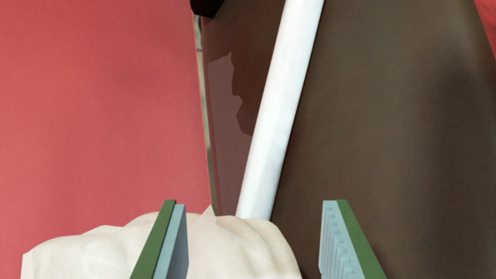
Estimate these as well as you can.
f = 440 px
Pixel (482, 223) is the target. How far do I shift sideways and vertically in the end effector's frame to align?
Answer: right: 21.7 cm / down: 14.7 cm
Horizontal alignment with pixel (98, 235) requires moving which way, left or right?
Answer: left
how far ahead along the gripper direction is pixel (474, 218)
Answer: 24.1 cm
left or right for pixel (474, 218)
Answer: right
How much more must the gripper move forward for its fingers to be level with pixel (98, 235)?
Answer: 21.1 cm
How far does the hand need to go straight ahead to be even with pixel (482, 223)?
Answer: 23.5 cm
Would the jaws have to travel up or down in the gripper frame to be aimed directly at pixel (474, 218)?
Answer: down
